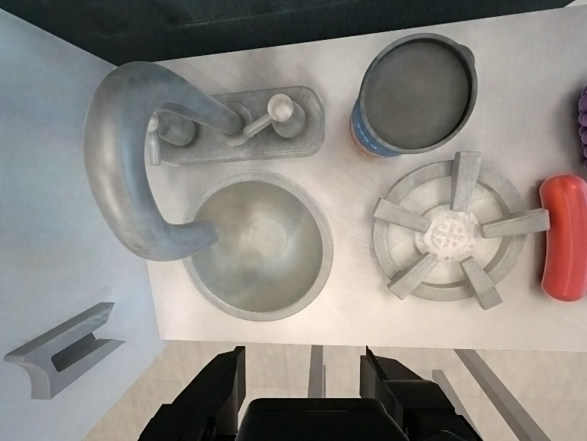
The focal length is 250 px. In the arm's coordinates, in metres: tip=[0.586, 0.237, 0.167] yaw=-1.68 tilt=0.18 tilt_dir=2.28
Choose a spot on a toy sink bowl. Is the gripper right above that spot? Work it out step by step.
Toy sink bowl: pixel (280, 264)
Going straight down, the gripper lands at: (316, 252)
Error right in the picture ≈ -0.044 m
Error up in the picture ≈ -0.026 m
Picture right, in the arm's axes = (cos(yaw), sin(yaw)) = (cos(-1.68), sin(-1.68)) = (-0.109, -0.994)
Picture up, in the arm's axes = (-sin(yaw), cos(yaw)) = (0.994, -0.109)
Move = error right × picture right + error up × picture up = -0.044 × (-0.109, -0.994) + (-0.026) × (0.994, -0.109) = (-0.021, 0.047) m
New position = tip + move = (0.586, 0.237) + (-0.021, 0.047) = (0.565, 0.284) m
Length of the move = √((-0.021)² + 0.047²) = 0.051 m
Lined up (within 0.02 m)? 0.051 ≥ 0.02, so no
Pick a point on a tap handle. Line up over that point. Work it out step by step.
Tap handle: pixel (288, 118)
Going straight down, the gripper lands at: (316, 252)
Error right in the picture ≈ -0.020 m
Error up in the picture ≈ 0.124 m
Picture right, in the arm's axes = (cos(yaw), sin(yaw)) = (cos(-1.68), sin(-1.68)) = (-0.109, -0.994)
Picture up, in the arm's axes = (-sin(yaw), cos(yaw)) = (0.994, -0.109)
Move = error right × picture right + error up × picture up = -0.020 × (-0.109, -0.994) + 0.124 × (0.994, -0.109) = (0.125, 0.006) m
New position = tip + move = (0.586, 0.237) + (0.125, 0.006) = (0.711, 0.243) m
Length of the move = √(0.125² + 0.006²) = 0.125 m
Lined up to begin with (within 0.02 m)? 0.125 ≥ 0.02, so no
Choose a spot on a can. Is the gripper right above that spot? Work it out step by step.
Can: pixel (408, 87)
Going straight down, the gripper lands at: (316, 252)
Error right in the picture ≈ 0.055 m
Error up in the picture ≈ 0.136 m
Picture right, in the arm's axes = (cos(yaw), sin(yaw)) = (cos(-1.68), sin(-1.68)) = (-0.109, -0.994)
Picture up, in the arm's axes = (-sin(yaw), cos(yaw)) = (0.994, -0.109)
Move = error right × picture right + error up × picture up = 0.055 × (-0.109, -0.994) + 0.136 × (0.994, -0.109) = (0.129, -0.069) m
New position = tip + move = (0.586, 0.237) + (0.129, -0.069) = (0.715, 0.168) m
Length of the move = √(0.129² + (-0.069)²) = 0.146 m
Lined up (within 0.02 m)? 0.146 ≥ 0.02, so no
